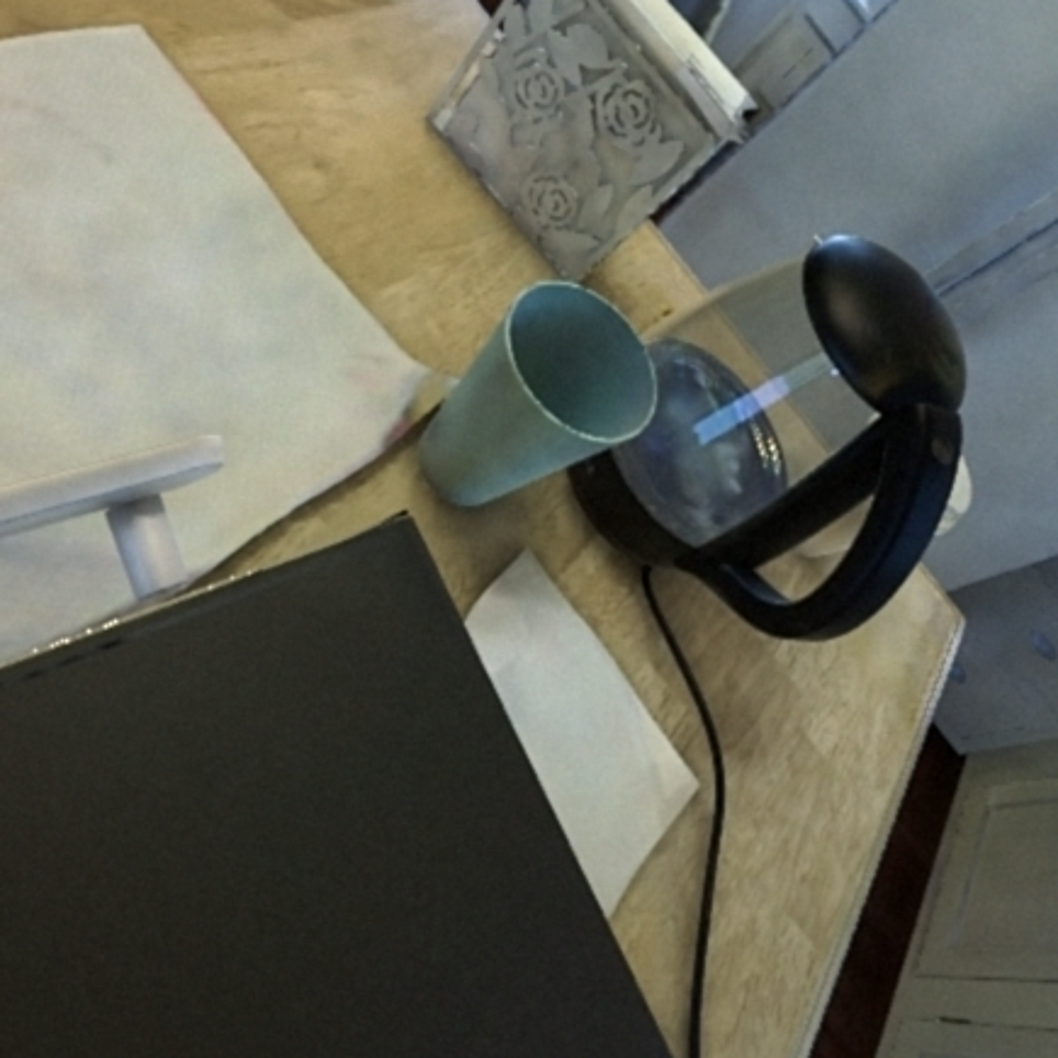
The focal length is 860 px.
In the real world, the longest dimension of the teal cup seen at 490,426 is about 132 mm.
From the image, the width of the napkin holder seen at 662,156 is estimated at 160 mm.
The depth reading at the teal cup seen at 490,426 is 422 mm.
